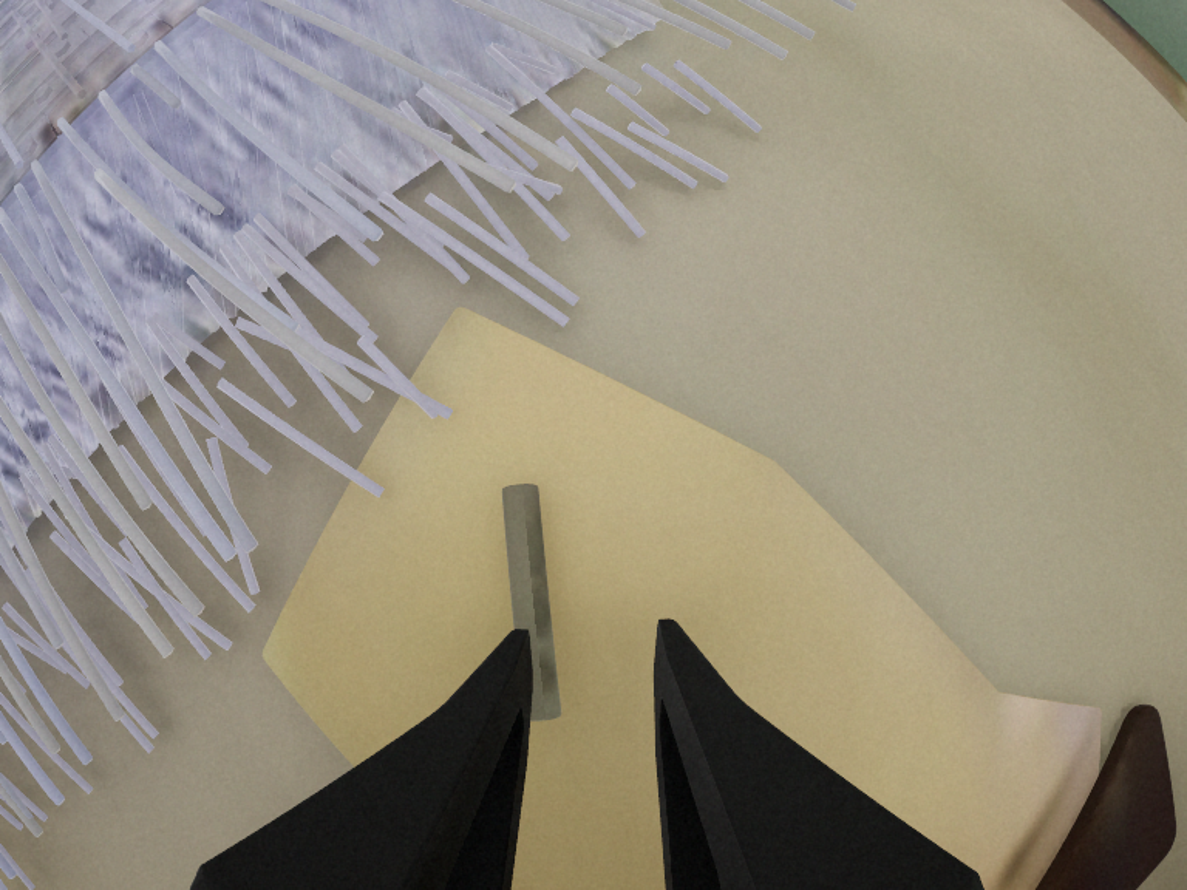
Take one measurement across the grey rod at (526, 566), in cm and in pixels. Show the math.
Physical size ≈ 4.9 cm
Edge pixels: (518, 483), (542, 719)
Apparent size = √((542 - 518)² + (719 - 483)²) = 237 px
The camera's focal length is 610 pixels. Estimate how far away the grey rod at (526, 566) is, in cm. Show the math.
Depth = focal length × physical size / apparent size = 610 × 4.9 / 237 = 12.6 cm
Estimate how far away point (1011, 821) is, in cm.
11.2
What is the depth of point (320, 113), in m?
0.132
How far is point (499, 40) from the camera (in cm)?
15.4
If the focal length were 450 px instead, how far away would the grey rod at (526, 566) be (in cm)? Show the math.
Depth = focal length × physical size / apparent size = 450 × 4.9 / 237 = 9.3 cm
